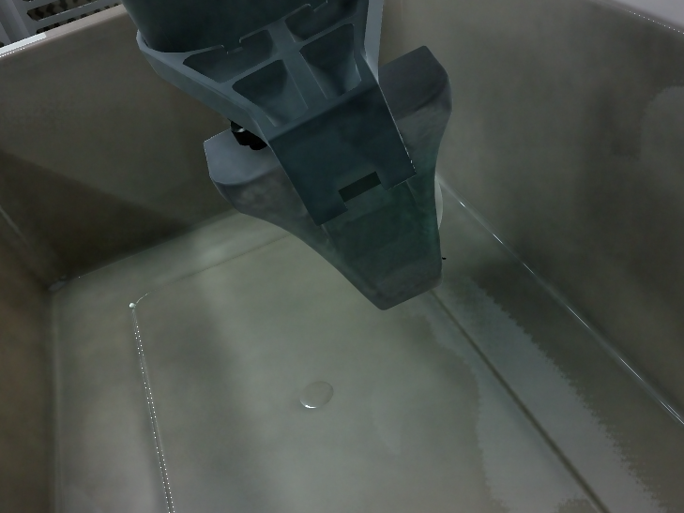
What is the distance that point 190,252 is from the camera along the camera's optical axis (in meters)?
0.302

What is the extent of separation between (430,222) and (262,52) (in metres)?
0.064

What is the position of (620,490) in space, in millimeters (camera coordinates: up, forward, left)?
(-56, 177, -67)

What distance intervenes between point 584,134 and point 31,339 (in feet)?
0.656

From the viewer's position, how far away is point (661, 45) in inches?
6.66

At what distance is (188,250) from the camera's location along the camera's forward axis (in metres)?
0.304

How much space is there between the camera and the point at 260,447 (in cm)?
21.1

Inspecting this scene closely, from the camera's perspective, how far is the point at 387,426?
0.207 meters

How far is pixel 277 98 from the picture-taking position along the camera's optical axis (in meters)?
0.134

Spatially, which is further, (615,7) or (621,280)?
(621,280)

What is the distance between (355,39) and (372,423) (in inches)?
4.67

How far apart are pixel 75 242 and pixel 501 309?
17.7cm

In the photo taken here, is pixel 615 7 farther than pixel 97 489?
No

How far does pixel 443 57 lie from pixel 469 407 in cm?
13.5

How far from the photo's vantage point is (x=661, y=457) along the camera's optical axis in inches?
7.14

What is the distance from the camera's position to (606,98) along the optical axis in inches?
7.54

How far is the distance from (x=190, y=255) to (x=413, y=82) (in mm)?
168

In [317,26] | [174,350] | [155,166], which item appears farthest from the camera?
[155,166]

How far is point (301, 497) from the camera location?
195 mm

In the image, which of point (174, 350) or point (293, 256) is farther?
point (293, 256)

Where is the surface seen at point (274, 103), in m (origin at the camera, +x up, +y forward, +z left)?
(0.028, 0.133, 0.012)

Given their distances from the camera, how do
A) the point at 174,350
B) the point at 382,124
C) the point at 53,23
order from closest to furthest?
the point at 382,124 < the point at 174,350 < the point at 53,23

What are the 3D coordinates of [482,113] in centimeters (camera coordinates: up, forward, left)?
(5.0, 25.5, -4.9)
